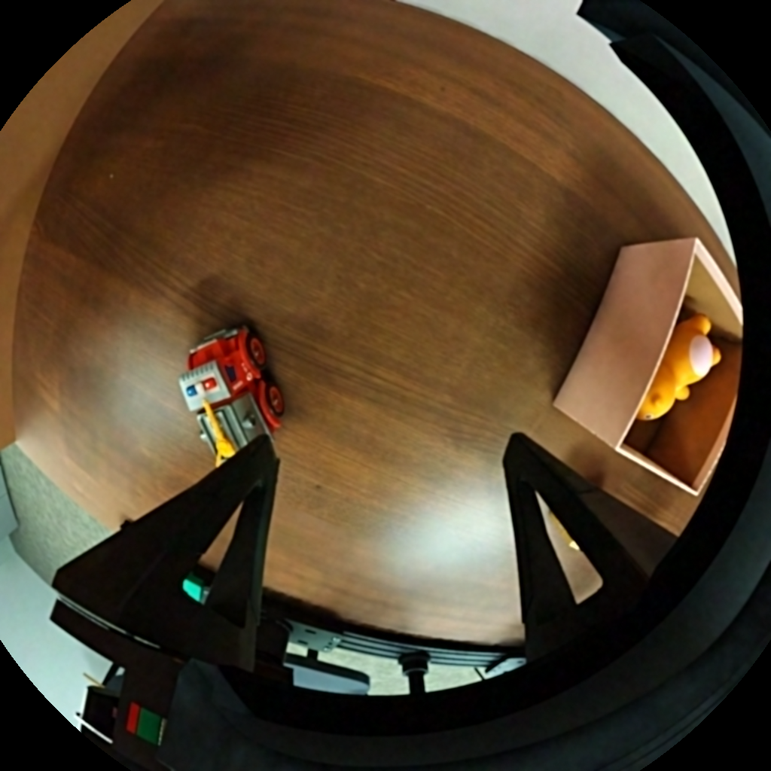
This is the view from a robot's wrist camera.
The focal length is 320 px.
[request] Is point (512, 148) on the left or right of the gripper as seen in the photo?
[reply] Right, as far as I can tell.
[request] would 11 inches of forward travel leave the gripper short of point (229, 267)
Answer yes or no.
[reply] No
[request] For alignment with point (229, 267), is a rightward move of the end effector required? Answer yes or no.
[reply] No
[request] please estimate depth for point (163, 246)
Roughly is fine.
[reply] Its depth is about 9 inches.
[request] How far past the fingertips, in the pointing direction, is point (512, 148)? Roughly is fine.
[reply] Looks like 9 inches.
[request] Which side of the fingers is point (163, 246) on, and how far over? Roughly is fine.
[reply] Just about 8 inches left.
